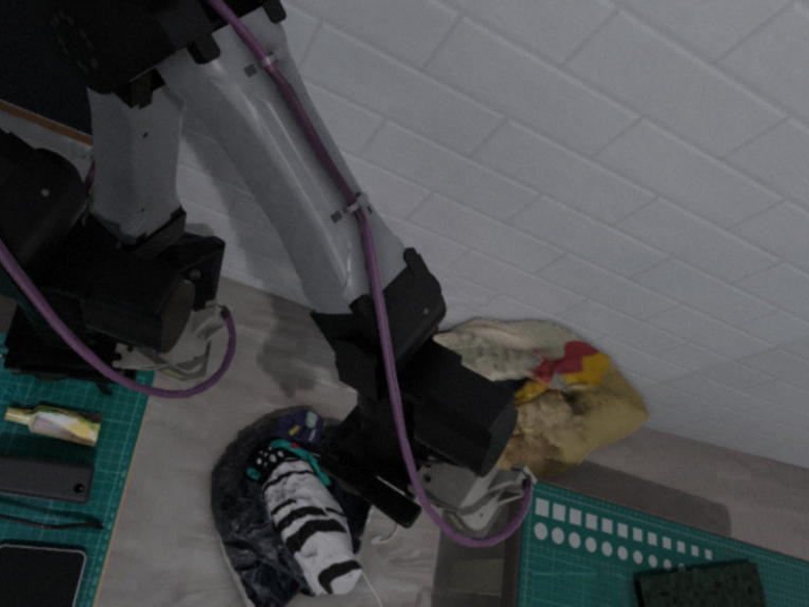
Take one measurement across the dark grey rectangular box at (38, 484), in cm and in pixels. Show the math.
True span: about 3.5 cm
Edge pixels: (37, 499), (42, 458)
Span in pixels = sqrt((42 - 37)^2 + (499 - 458)^2) = 41 px
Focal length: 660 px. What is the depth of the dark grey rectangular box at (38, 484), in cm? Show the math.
Depth = focal length * true span / span in pixels = 660 * 3.5 / 41 = 56.3 cm
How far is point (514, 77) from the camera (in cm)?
58.7
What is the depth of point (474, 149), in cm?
68.1
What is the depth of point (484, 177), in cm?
72.0
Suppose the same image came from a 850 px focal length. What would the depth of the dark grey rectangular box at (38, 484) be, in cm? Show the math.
Depth = focal length * true span / span in pixels = 850 * 3.5 / 41 = 72.6 cm
